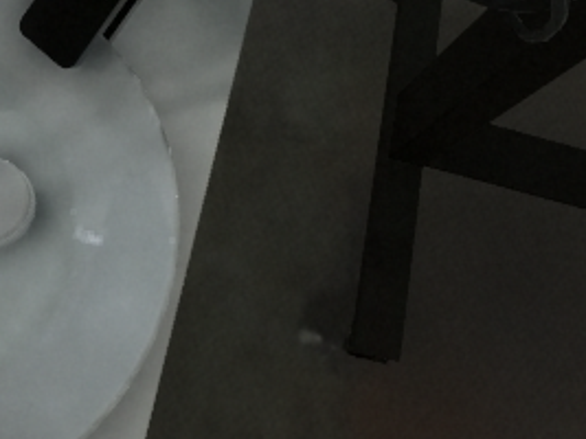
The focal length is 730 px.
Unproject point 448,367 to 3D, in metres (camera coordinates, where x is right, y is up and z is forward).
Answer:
(0.208, -0.203, 1.079)

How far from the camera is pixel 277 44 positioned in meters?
1.110

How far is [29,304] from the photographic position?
21.8 cm

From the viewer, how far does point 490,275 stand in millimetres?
1128

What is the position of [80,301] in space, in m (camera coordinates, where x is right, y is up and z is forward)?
(-0.066, -0.025, 0.219)

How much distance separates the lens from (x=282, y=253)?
1044 millimetres

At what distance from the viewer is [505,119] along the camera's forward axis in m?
1.192

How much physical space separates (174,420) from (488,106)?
54.2cm

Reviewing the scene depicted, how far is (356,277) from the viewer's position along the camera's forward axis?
1068 mm

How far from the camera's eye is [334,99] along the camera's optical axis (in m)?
1.117

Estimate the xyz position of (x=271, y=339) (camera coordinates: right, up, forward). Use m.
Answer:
(-0.034, -0.162, 1.014)

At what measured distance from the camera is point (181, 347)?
0.976 m

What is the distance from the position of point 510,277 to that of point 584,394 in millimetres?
186

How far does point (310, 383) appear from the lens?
3.339ft
